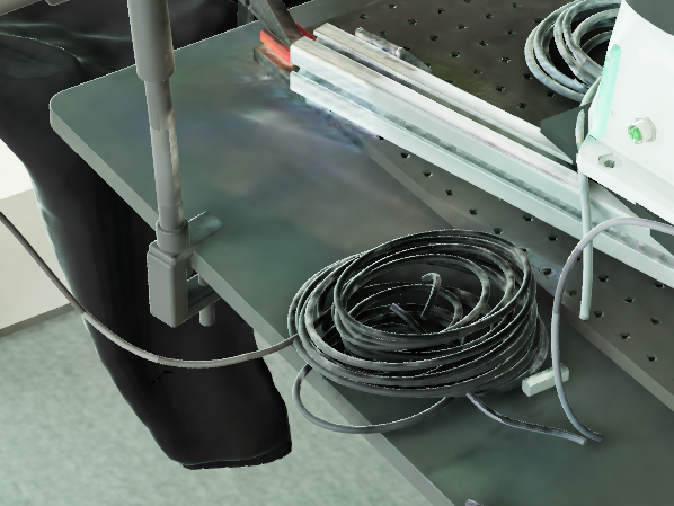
[request] Tell me the distance from the camera to the coiled grey cable near (608, 7).
[reply] Roughly 6.2 ft.
[request] depth from camera for the coiled black cable near (334, 364)
[reply] Roughly 5.1 ft.
[request] Which object, point (473, 213) or point (222, 331), has more distance to the camera?
[reply] Point (222, 331).
[request] From this vantage point, how far off is point (333, 256)?
[reply] Roughly 5.5 ft.
